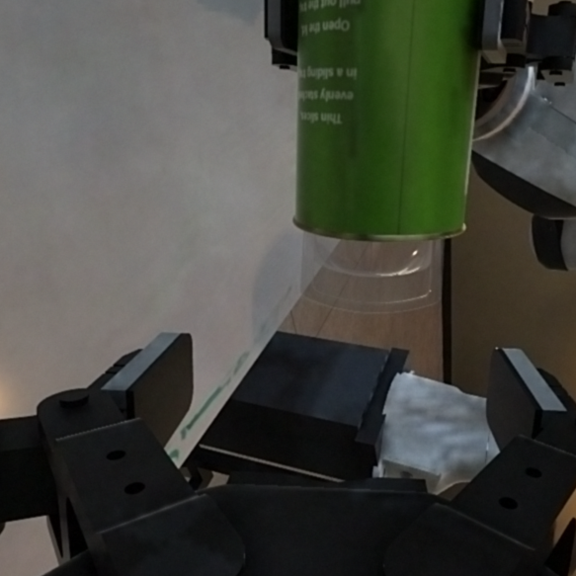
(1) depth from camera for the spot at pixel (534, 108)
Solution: Looks like 14.0 inches.
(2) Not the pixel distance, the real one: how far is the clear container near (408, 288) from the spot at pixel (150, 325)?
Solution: 7.6 inches
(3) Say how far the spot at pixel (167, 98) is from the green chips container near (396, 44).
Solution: Approximately 8.4 inches.
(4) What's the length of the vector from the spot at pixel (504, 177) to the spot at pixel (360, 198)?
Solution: ~9.8 inches
